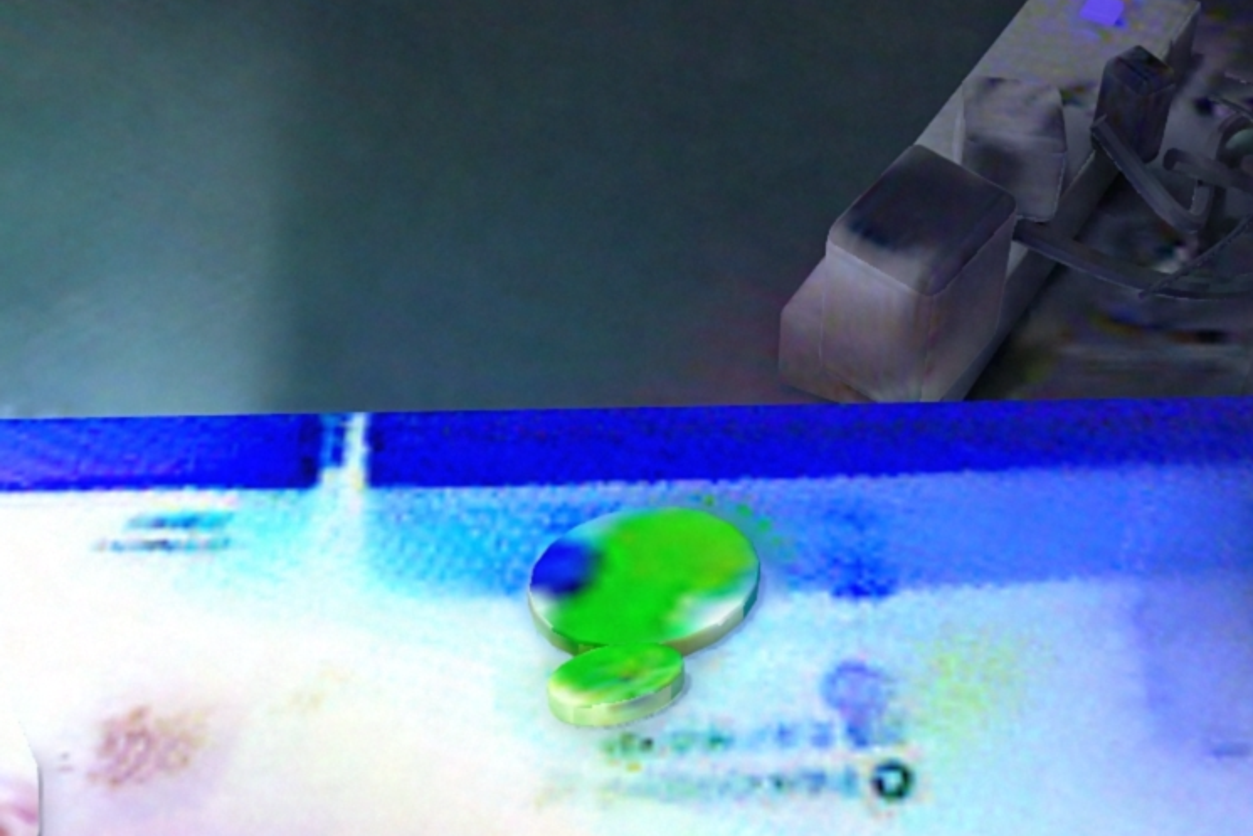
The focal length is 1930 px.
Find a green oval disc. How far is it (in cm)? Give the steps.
Position in the image: (678, 562)
Endpoints: (541, 632), (758, 589)
Span in the image = sqrt((758 - 541)**2 + (632 - 589)**2) = 221 px
Real span ~ 5.1 cm
Depth = focal length * real span / span in the image = 1930 * 5.1 / 221 = 44.5 cm
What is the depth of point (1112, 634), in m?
0.463
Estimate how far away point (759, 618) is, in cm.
45.9
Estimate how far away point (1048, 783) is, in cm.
43.6
